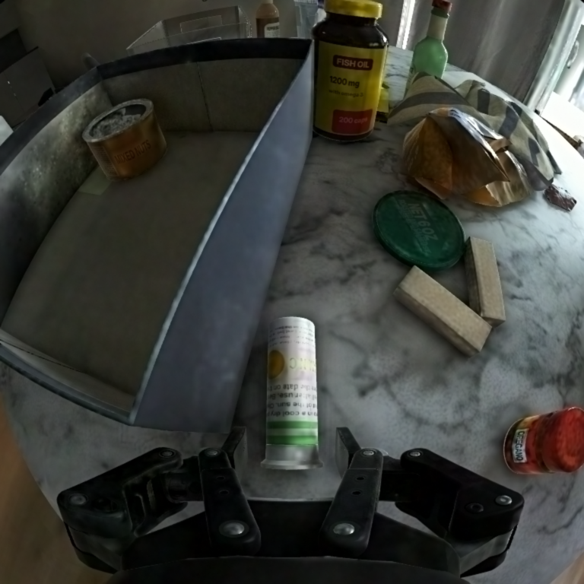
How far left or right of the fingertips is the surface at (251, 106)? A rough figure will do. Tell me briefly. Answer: About 4 cm left, I think.
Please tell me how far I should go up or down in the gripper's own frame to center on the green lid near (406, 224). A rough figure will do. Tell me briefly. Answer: Go 15 cm up.
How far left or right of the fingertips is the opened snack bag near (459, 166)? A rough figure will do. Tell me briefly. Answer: About 16 cm right, I think.
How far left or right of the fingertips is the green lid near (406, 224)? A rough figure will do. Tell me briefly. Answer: About 10 cm right, I think.
